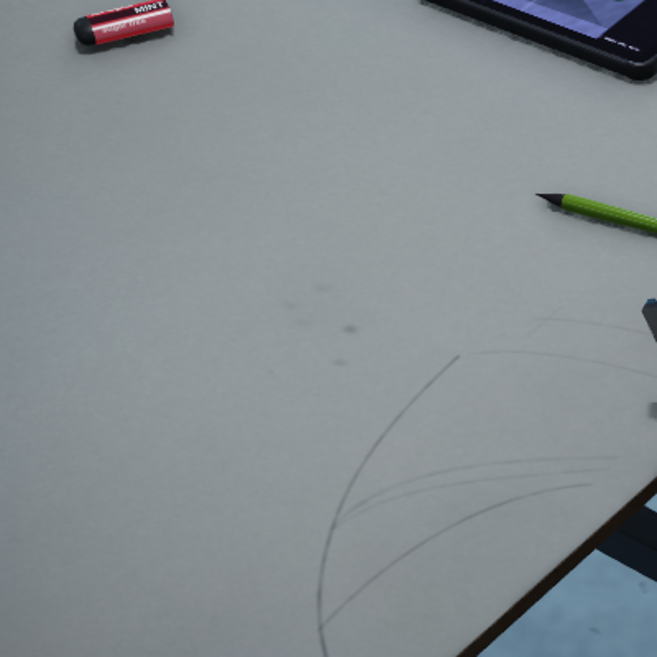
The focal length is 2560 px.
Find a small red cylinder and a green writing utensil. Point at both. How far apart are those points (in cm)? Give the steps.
Small red cylinder: pixel (122, 25), depth: about 161.0 cm
Green writing utensil: pixel (582, 207), depth: about 145.7 cm
Offset across the image: about 31.0 cm
Depth offset = 161.0 - 145.7 = 15.3 cm
Distance = sqrt(offset across the image^2 + depth offset^2) = sqrt(31.0^2 + 15.3^2) = 34.6 cm
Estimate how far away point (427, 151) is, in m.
1.516
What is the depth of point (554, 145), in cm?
151.7
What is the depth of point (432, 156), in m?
1.512
